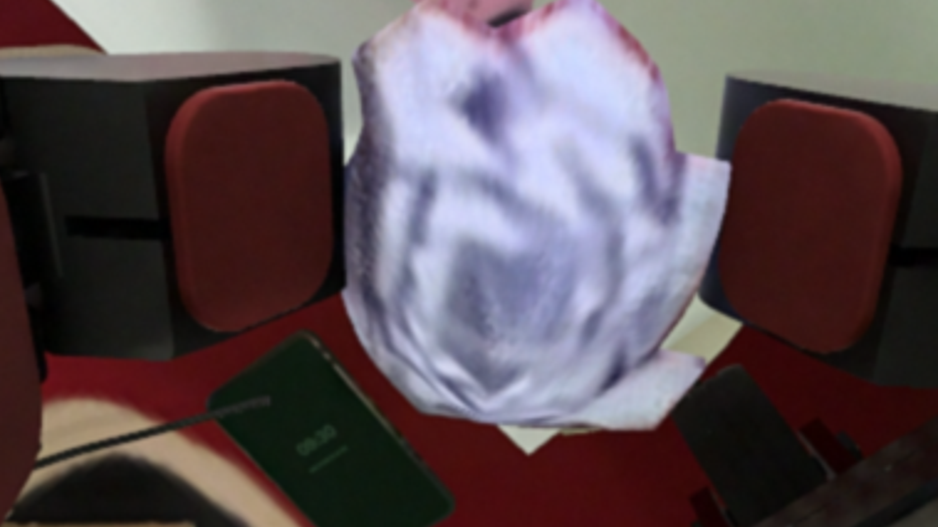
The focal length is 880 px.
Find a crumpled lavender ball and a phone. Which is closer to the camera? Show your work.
Crumpled lavender ball: pixel (520, 211), depth ≈ 13.2 cm
Phone: pixel (320, 444), depth ≈ 52.0 cm
Compare the depths: 13.2 < 52.0
Closer: crumpled lavender ball
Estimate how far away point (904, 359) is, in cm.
12.3
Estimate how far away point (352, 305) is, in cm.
15.6
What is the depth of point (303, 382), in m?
0.506
